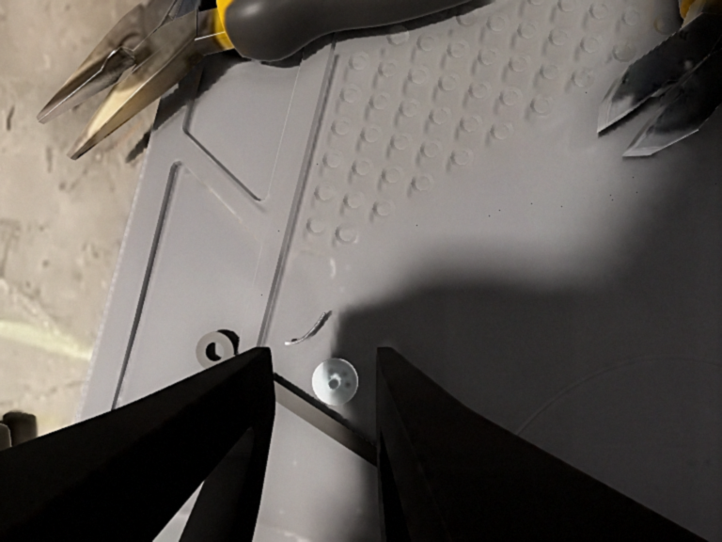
**Distance of the yellow black diagonal cutters @ (682, 57) from the lens, in m?**
0.082

**Of the two, the spot at pixel (468, 528) and the yellow black long nose pliers @ (165, 24), which is closest to the camera?**
spot at pixel (468, 528)

**In three-dimensional space, how far apart are the small white disc @ (332, 373) and the spot at pixel (180, 199), in m?**
0.060

**What is the Euclidean distance between the spot at pixel (547, 450) and the yellow black long nose pliers @ (165, 24), in m?**
0.133

**how far between the yellow black diagonal cutters @ (682, 57) and the spot at pixel (548, 175)
Give it in m.**
0.032

**Give me the range from the camera to the spot at pixel (314, 409). Give it in m.**
0.099

**camera to the small white disc @ (332, 373) distance pls
Give it in m.**
0.099

**How much distance separates the camera from the spot at pixel (274, 450), in m?**
0.102

